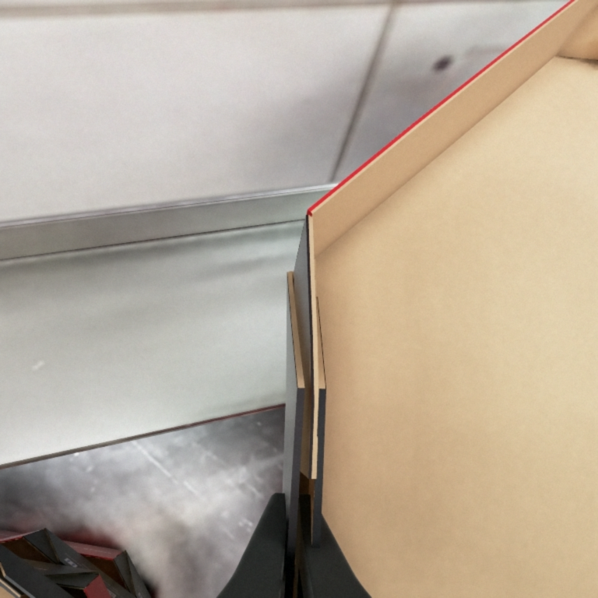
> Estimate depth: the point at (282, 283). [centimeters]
around 36.3 centimeters
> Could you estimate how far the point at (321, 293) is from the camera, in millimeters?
around 124 millimeters
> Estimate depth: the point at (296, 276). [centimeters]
around 11.5 centimeters
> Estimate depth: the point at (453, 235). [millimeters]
around 135 millimeters
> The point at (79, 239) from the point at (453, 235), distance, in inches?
around 12.3 inches
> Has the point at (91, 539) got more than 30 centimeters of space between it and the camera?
yes
